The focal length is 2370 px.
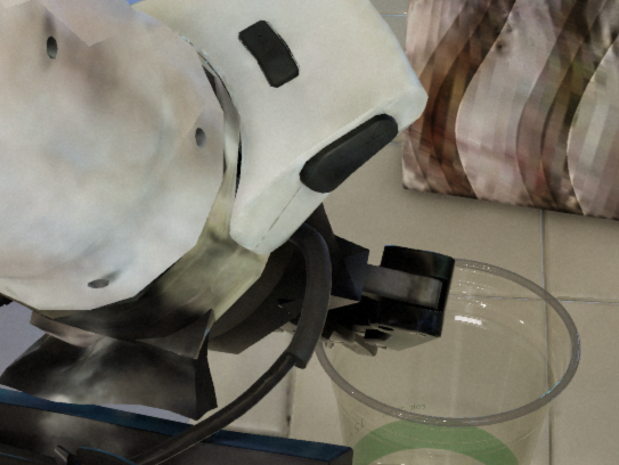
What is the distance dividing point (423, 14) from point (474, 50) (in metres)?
0.029

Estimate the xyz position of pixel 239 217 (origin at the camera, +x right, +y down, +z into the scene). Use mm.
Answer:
(-19, -4, 651)

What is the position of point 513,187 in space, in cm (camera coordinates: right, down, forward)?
(9.6, -2.1, 110.9)

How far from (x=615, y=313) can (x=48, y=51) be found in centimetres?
54.5

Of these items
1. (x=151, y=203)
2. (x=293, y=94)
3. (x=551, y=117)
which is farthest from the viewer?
(x=551, y=117)

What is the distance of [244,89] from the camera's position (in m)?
0.661

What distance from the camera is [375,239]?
1.096 m

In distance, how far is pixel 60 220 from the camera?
584 mm

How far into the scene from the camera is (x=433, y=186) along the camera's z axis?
3.670 feet

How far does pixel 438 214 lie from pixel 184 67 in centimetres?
48.4

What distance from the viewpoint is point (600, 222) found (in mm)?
1108

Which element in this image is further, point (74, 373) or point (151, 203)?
point (74, 373)

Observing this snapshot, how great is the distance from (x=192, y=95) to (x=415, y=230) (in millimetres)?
477

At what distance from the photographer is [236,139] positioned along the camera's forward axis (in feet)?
2.132

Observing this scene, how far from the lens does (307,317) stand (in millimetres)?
674

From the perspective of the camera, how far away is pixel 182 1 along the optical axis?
26.55 inches

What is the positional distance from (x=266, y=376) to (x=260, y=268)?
0.033 meters

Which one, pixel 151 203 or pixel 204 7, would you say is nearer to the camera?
pixel 151 203

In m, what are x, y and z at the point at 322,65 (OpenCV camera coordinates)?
(0.004, -0.047, 0.661)

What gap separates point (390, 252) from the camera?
0.764 metres

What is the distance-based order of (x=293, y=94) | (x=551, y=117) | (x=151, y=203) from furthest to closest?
1. (x=551, y=117)
2. (x=293, y=94)
3. (x=151, y=203)

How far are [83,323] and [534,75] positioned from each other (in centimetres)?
44.8

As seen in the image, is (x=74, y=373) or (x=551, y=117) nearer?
(x=74, y=373)
